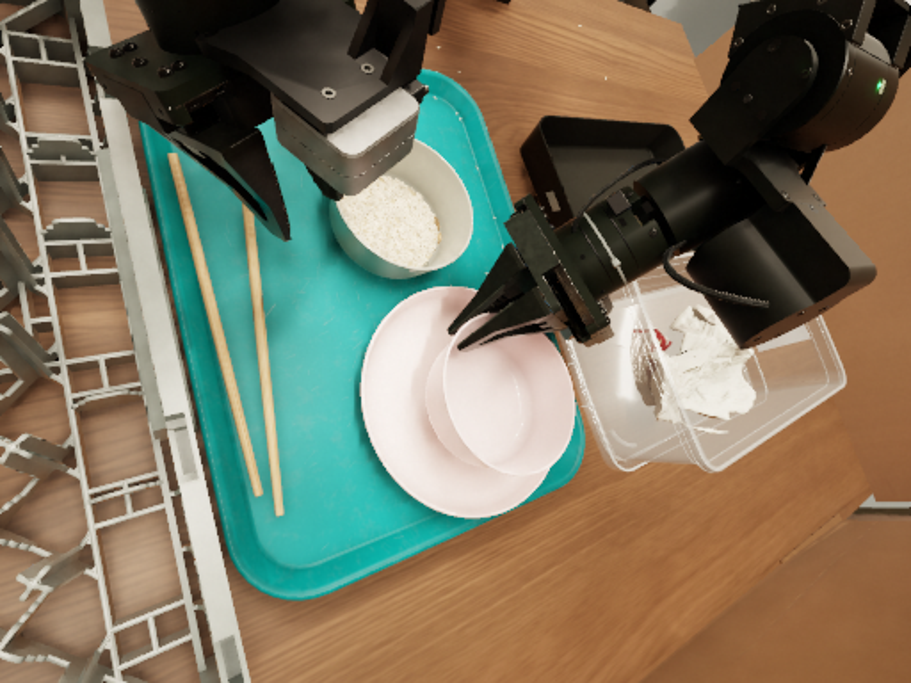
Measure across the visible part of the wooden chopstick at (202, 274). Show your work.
True size: about 24.1 cm
Opposite edges: (172, 153), (258, 496)
Size in pixels = sqrt((258 - 172)^2 + (496 - 153)^2) = 354 px
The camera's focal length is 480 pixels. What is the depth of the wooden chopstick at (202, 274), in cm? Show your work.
Distance = focal length * true size / size in pixels = 480 * 24.1 / 354 = 32.7 cm
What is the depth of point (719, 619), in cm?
48.3
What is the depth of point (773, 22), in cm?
23.2
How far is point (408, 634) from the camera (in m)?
0.338
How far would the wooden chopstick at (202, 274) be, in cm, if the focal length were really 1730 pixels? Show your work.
Distance = focal length * true size / size in pixels = 1730 * 24.1 / 354 = 117.8 cm
